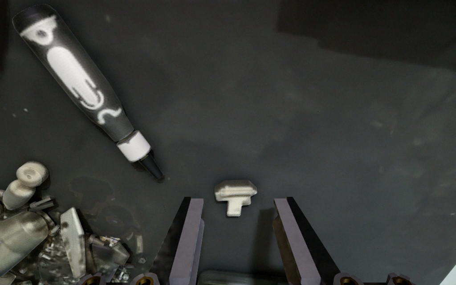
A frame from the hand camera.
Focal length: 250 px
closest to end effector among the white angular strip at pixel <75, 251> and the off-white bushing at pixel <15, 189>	the white angular strip
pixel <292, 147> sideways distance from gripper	4 cm right
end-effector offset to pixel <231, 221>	0 cm left, 4 cm down and 4 cm forward
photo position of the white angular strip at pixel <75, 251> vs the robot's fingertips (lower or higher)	lower
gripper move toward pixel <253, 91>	1 cm right, 7 cm up and 2 cm forward
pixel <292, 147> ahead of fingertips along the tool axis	3 cm
